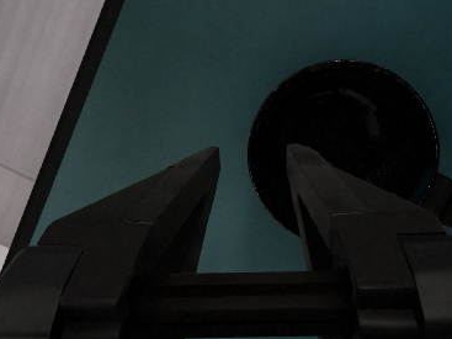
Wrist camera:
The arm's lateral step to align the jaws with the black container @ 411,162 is 70 millimeters right.
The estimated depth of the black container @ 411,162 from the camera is 174 millimeters.
